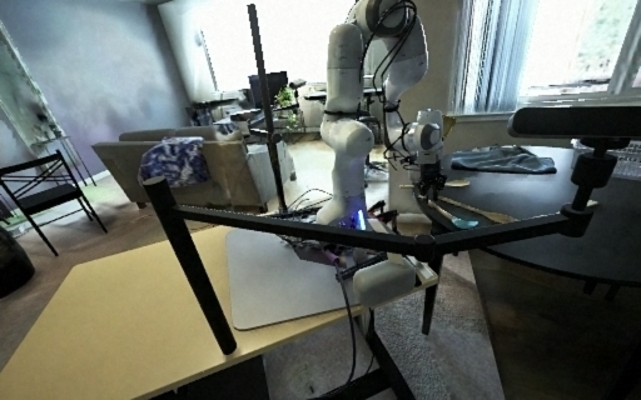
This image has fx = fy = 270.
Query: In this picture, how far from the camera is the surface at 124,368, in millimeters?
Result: About 683 mm.
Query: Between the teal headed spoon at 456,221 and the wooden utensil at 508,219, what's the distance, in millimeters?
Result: About 174 mm.
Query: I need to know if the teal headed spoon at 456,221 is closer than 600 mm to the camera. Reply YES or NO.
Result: NO.
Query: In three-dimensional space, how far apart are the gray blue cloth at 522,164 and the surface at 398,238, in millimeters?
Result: About 1332 mm.
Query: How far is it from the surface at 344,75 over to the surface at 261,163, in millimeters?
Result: About 1916 mm.
